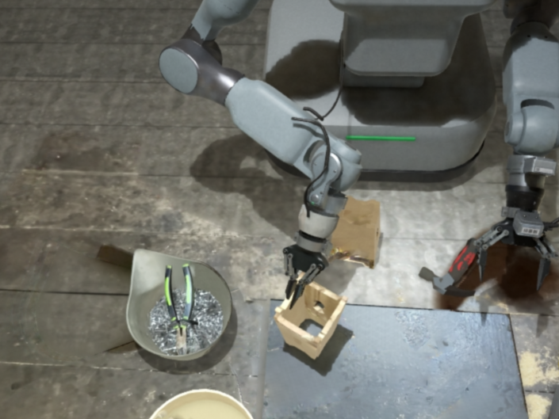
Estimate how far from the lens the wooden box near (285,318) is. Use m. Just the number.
1.11
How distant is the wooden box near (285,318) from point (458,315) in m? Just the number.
0.41
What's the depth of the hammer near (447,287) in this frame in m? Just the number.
1.27
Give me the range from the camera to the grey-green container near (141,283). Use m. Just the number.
1.22
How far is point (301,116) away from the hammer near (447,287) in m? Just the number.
0.56
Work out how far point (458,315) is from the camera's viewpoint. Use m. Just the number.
1.24
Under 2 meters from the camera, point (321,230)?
Yes
